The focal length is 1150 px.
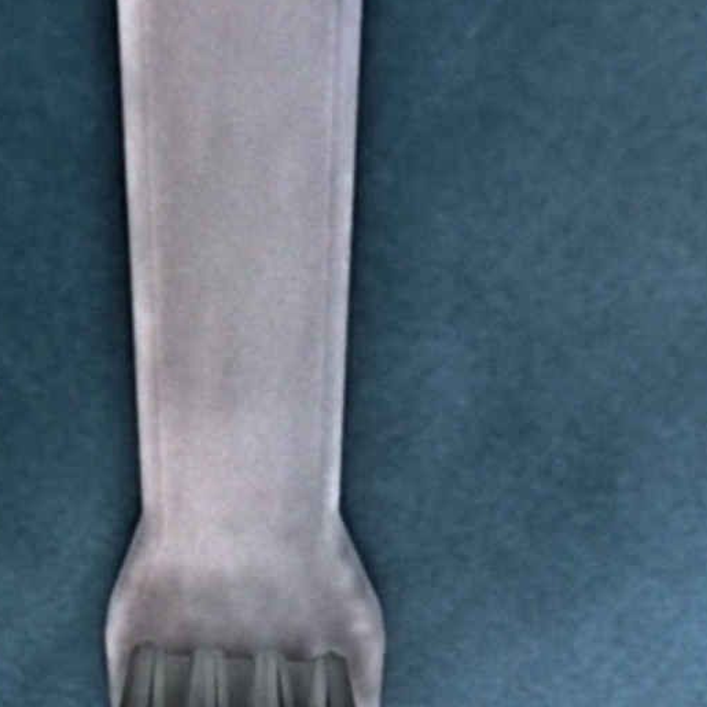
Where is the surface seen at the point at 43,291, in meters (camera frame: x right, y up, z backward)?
(-0.037, 0.007, -0.135)

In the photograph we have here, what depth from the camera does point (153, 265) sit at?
0.406 ft

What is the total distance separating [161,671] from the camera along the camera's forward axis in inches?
5.58

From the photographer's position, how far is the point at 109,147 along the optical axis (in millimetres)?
129

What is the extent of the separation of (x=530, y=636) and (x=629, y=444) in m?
0.03

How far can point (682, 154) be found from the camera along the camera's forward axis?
0.14m

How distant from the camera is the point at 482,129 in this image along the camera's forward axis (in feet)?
0.43

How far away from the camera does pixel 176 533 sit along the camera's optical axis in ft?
0.46

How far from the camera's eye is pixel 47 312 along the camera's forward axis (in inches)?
5.37

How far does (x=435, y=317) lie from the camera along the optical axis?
14.1 cm

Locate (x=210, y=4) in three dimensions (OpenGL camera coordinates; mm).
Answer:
(-14, 33, -113)

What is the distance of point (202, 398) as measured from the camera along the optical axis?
0.430 ft

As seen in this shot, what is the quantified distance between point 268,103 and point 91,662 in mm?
86

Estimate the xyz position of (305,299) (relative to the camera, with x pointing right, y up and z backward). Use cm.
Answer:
(-0.6, 0.6, -12.7)
